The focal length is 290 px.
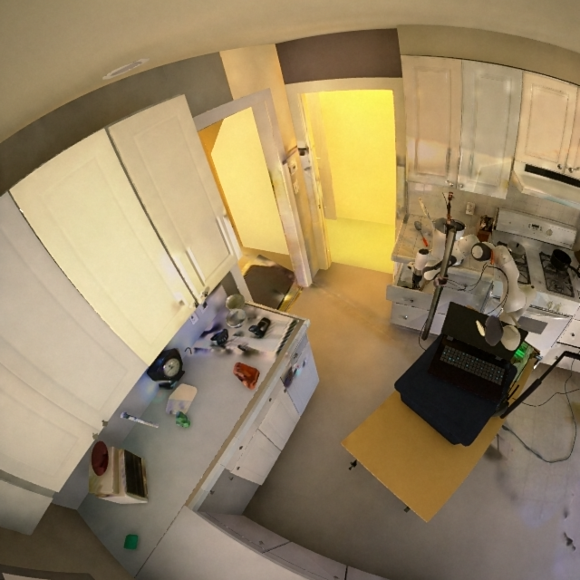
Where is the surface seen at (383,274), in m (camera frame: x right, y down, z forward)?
(1.074, -0.182, 3.191)

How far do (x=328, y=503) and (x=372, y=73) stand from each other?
10.341ft

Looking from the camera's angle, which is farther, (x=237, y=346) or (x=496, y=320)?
(x=237, y=346)

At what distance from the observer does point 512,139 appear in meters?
1.24

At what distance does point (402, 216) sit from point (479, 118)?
1194 millimetres

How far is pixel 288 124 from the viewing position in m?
2.22

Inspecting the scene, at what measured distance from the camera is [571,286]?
142.8 cm

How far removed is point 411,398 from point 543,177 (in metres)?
1.64

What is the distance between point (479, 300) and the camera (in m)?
1.88

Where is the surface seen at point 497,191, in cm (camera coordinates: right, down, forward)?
(141.7, -67.3, 154.7)

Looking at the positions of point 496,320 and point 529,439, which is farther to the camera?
point 529,439

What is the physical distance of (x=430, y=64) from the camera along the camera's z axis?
3.926 feet

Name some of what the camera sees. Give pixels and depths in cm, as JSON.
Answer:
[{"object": "cabinet door", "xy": [488, 132], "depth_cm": 131.2}, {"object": "kitchen scales", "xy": [172, 362], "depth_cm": 154.8}, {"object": "cupboard door", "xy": [424, 140], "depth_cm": 158.4}]

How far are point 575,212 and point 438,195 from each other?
4.080 ft

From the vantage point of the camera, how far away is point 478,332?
1.13 meters

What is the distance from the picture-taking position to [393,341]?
100.95 inches

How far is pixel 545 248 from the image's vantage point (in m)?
1.73
